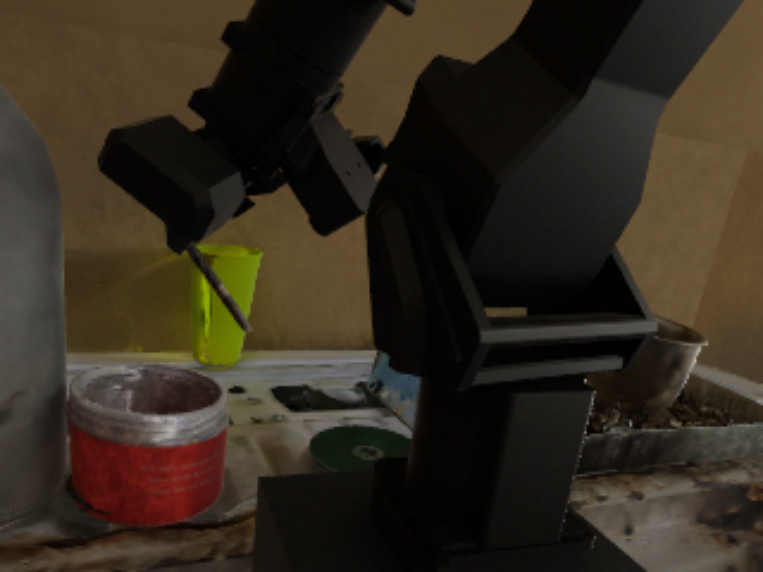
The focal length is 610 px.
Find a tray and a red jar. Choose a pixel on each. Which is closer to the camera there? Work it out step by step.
Tray: pixel (749, 437), depth: about 61.4 cm
Red jar: pixel (153, 477), depth: about 37.5 cm
Depths: 37.5 < 61.4
Answer: red jar
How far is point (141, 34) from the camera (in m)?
0.620
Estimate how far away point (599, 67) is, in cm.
15.9
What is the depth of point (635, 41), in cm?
15.6
